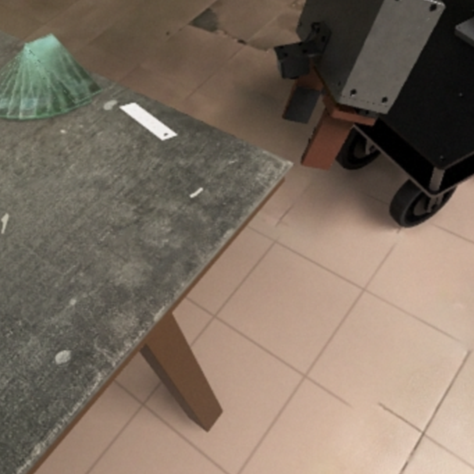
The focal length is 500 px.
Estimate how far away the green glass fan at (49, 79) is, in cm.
70.5
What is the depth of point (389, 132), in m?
1.20
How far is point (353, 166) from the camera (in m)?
1.48
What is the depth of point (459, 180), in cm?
109.7
